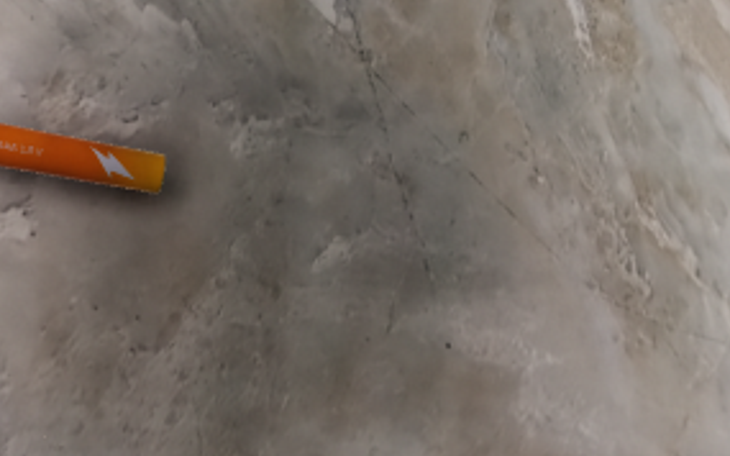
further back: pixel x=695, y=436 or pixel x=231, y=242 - Pixel x=695, y=436
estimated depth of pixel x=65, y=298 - 13 cm
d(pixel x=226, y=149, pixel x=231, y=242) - 3 cm
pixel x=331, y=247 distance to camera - 17 cm
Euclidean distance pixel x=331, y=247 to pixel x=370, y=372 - 4 cm
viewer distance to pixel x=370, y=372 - 16 cm
